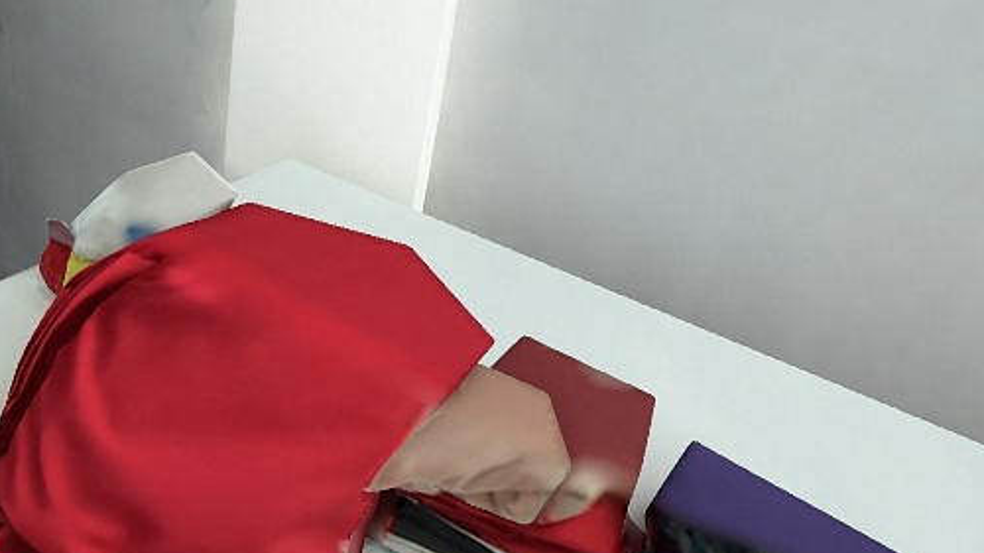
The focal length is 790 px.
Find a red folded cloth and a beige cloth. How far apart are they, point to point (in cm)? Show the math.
Red folded cloth: pixel (278, 329), depth ≈ 45.3 cm
Beige cloth: pixel (453, 459), depth ≈ 43.6 cm
Gap across the image ≈ 12.2 cm
Depth gap = 45.3 - 43.6 = 1.7 cm
Straight-line distance = sqrt(gap across the image^2 + depth gap^2) = sqrt(12.2^2 + 1.7^2) = 12.3 cm
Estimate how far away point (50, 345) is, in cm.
44.3
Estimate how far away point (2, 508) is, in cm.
40.1
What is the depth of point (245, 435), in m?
0.405
